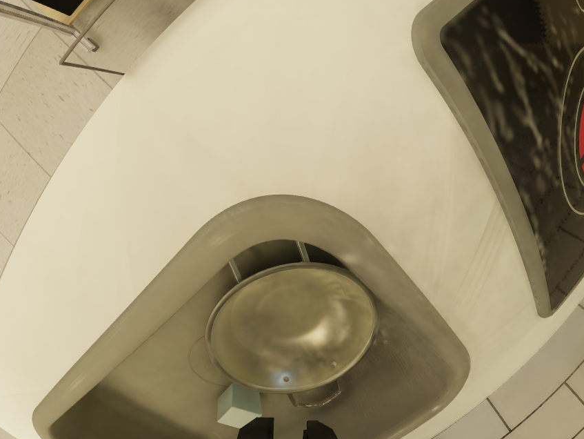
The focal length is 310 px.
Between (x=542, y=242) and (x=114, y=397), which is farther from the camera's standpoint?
(x=114, y=397)

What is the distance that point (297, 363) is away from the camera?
7.65 inches

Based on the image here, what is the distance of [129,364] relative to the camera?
0.622 feet

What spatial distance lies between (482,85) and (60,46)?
2.937ft

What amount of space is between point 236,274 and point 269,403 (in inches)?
5.70

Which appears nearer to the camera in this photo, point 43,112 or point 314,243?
point 314,243

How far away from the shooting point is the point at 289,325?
0.634ft

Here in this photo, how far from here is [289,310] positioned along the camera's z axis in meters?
0.19

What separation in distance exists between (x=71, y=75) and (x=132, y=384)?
2.514 ft

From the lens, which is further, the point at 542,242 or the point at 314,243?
the point at 542,242

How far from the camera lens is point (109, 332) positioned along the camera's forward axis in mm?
99

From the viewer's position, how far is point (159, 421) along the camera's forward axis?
0.21 meters

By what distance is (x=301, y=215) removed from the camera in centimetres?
9.2

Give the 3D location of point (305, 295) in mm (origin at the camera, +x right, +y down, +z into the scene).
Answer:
(8, 46, 187)

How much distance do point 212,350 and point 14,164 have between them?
91.3 centimetres

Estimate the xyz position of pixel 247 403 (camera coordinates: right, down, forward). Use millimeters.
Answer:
(-29, 131, 197)

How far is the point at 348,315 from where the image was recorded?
0.19 m
